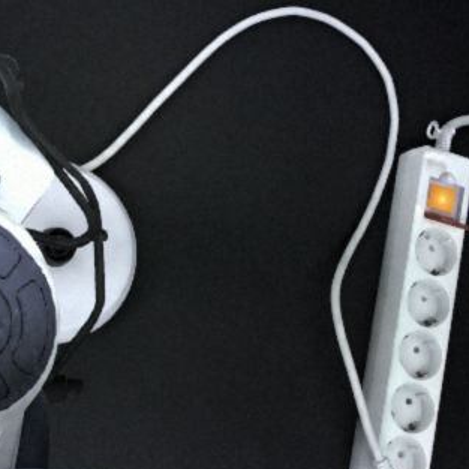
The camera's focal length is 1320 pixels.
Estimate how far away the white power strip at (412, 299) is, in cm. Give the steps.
Actual size ~ 6.0 cm
Endpoints: (377, 293), (453, 306)
Size in the image = sqrt((453 - 377)**2 + (306 - 293)**2) = 77 px
Distance from the camera = focal length * actual size / size in the image = 1320 * 6.0 / 77 = 102.9 cm
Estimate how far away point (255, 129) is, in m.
1.05
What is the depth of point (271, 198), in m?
1.05
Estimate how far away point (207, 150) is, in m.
1.04
